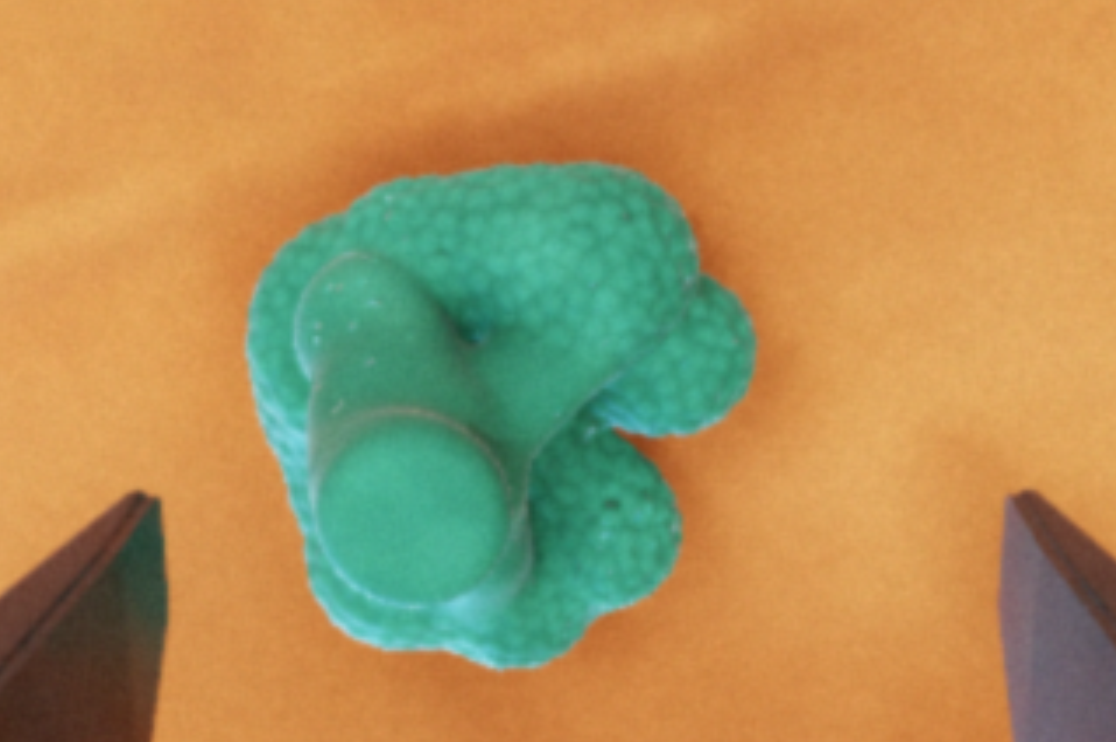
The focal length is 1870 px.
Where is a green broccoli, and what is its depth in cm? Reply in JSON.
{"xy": [495, 369], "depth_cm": 16.9}
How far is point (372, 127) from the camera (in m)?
0.19
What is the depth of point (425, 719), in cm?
22.9
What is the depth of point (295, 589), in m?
0.22
